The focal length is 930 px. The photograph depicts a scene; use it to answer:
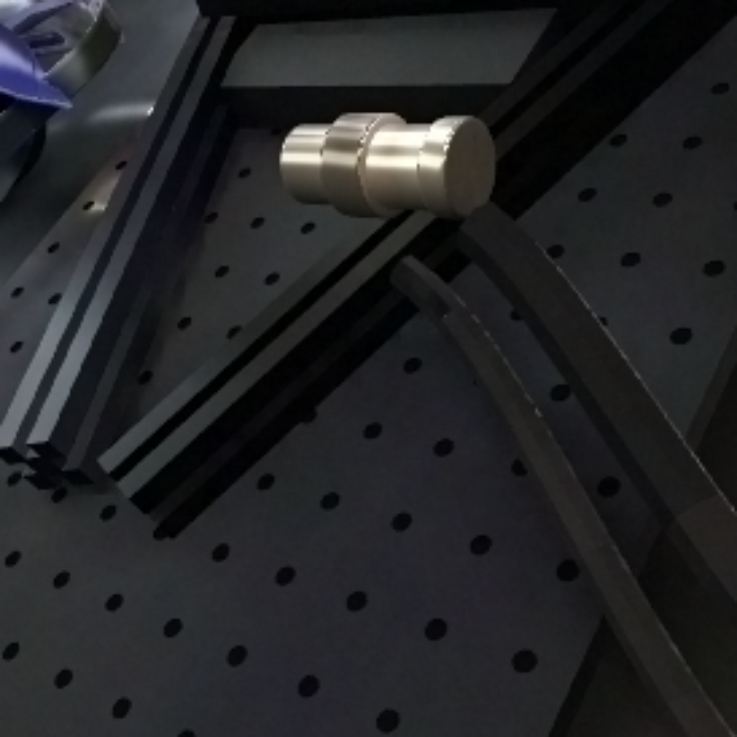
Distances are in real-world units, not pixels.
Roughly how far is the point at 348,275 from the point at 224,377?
0.048m

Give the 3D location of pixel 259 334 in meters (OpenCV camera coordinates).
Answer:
(-0.032, -0.008, 0.289)

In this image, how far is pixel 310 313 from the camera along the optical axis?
0.937 ft

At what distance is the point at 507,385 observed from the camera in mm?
236

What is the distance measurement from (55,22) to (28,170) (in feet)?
0.264

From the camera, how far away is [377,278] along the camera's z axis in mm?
287

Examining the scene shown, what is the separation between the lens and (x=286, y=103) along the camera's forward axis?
15.39 inches

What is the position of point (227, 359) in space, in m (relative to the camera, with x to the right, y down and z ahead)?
(-0.041, -0.001, 0.287)

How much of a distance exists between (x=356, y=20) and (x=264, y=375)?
0.596ft

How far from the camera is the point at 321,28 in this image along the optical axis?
1.320ft

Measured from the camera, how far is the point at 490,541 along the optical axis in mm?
236

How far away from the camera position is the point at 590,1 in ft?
1.098

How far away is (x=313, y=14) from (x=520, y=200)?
14.6 centimetres

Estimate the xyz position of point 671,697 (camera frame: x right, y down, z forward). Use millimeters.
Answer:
(63, 68, 181)

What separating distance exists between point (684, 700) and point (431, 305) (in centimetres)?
12.3

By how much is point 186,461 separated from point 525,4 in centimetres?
20.1

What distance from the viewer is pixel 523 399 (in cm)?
23.4

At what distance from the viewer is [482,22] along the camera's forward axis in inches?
14.03
